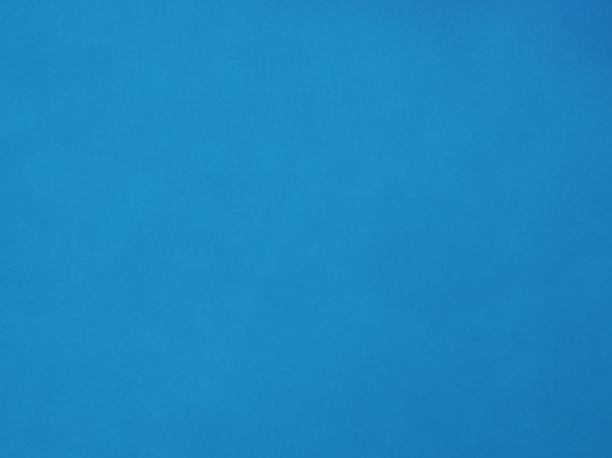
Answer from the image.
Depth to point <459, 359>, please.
About 8.8 cm.
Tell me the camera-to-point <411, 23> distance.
About 8.6 cm.
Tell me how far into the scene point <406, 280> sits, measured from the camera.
About 8.7 cm.
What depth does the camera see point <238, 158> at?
About 8.6 cm.
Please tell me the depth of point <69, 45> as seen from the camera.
About 8.5 cm.
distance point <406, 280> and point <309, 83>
About 1.6 cm.
